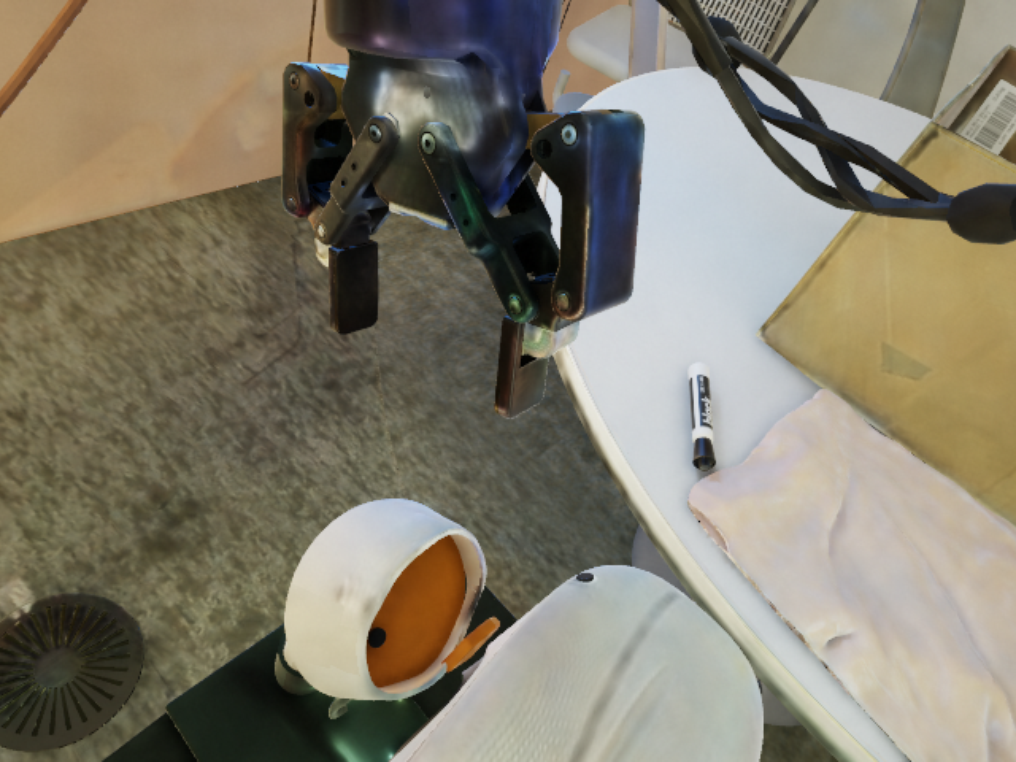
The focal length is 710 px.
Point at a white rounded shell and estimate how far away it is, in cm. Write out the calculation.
Pixel: (356, 623)
Edge pixels: (292, 667), (474, 537)
Size in the image = sqrt((474 - 292)^2 + (667 - 537)^2) = 224 px
Actual size ≈ 10.0 cm
Depth = focal length * actual size / size in the image = 710 * 10.0 / 224 = 31.7 cm
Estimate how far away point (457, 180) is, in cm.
22.0
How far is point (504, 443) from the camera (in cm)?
148.9
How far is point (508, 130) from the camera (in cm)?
20.9
